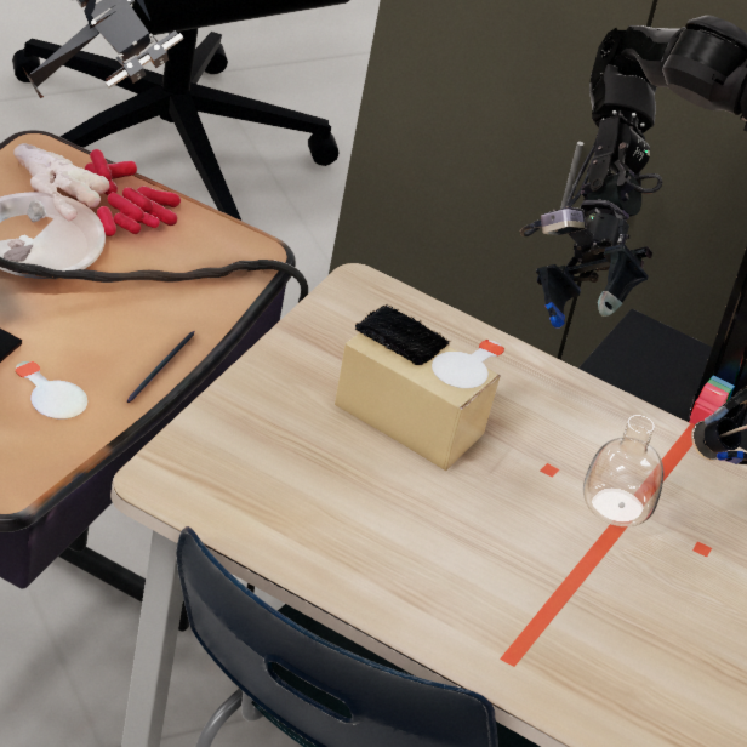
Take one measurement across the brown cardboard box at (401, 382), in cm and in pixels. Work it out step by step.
Actual size ≈ 21.0 cm
Edge pixels: (344, 349), (484, 429)
Size in pixels = √((484 - 344)² + (429 - 349)²) = 161 px
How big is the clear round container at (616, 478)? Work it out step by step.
Actual size ≈ 14.2 cm
Edge pixels: (610, 523), (645, 417)
Size in pixels = √((645 - 610)² + (523 - 417)²) = 112 px
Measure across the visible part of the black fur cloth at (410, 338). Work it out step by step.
Actual size ≈ 11.1 cm
Edge pixels: (366, 313), (437, 354)
Size in pixels = √((437 - 366)² + (354 - 313)²) = 82 px
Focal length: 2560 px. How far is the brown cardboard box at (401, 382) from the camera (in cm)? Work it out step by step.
Distance = focal length × actual size / size in pixels = 2560 × 21.0 / 161 = 333.9 cm
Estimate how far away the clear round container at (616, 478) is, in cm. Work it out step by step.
Distance = focal length × actual size / size in pixels = 2560 × 14.2 / 112 = 324.6 cm
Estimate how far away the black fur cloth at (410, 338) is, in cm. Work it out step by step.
Distance = focal length × actual size / size in pixels = 2560 × 11.1 / 82 = 346.5 cm
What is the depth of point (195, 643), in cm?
395.2
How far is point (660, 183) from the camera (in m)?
3.297
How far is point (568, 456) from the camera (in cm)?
328.9
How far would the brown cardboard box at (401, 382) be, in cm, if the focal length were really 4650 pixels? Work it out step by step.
Distance = focal length × actual size / size in pixels = 4650 × 21.0 / 161 = 606.5 cm
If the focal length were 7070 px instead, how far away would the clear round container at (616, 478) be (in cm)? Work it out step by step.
Distance = focal length × actual size / size in pixels = 7070 × 14.2 / 112 = 896.4 cm
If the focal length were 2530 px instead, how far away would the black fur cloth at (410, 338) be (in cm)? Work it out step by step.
Distance = focal length × actual size / size in pixels = 2530 × 11.1 / 82 = 342.5 cm
